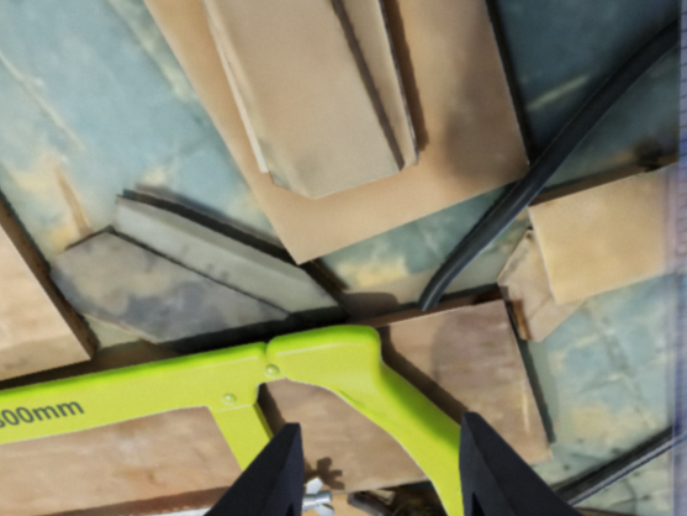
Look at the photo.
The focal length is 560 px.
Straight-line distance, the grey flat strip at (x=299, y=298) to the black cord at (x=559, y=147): 113 millimeters.
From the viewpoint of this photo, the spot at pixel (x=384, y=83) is 167 millimeters away.
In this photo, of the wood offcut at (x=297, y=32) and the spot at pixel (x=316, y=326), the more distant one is the spot at pixel (x=316, y=326).
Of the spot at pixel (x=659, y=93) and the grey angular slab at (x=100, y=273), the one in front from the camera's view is the spot at pixel (x=659, y=93).
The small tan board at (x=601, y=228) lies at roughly 201 millimeters from the camera.
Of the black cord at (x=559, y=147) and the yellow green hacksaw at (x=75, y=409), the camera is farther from the yellow green hacksaw.
